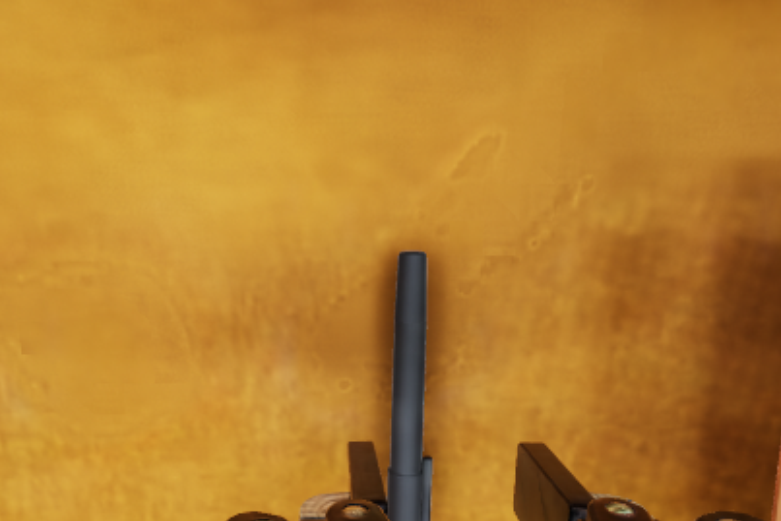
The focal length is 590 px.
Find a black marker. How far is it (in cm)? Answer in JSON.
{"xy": [411, 374], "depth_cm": 21.7}
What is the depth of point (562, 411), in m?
0.235
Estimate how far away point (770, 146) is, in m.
0.208
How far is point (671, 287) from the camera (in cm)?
22.1
